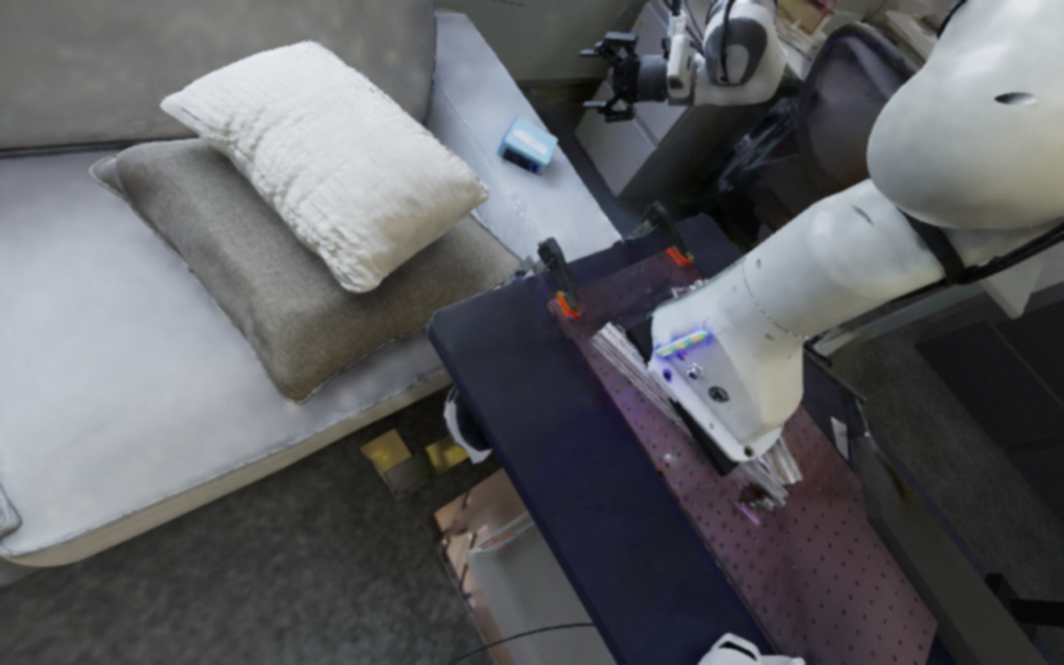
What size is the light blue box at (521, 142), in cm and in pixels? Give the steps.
True span ≈ 12.0 cm
Endpoints: (505, 134), (551, 158)
Span in the image = √((551 - 505)² + (158 - 134)²) = 52 px
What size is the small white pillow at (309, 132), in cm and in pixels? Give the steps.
True span ≈ 35.6 cm
Endpoints: (237, 61), (426, 246)
Span in the image = √((426 - 237)² + (246 - 61)²) = 264 px
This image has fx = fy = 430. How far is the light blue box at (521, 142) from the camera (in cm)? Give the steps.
Distance = focal length × true span / span in the image = 430 × 12.0 / 52 = 99.2 cm
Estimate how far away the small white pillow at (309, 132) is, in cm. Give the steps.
Distance = focal length × true span / span in the image = 430 × 35.6 / 264 = 58.0 cm
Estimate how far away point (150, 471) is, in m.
0.598
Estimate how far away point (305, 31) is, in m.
0.818
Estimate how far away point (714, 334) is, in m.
0.461
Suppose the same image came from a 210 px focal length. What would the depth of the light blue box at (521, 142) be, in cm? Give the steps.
Distance = focal length × true span / span in the image = 210 × 12.0 / 52 = 48.5 cm
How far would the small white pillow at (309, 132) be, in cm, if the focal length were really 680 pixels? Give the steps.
Distance = focal length × true span / span in the image = 680 × 35.6 / 264 = 91.7 cm
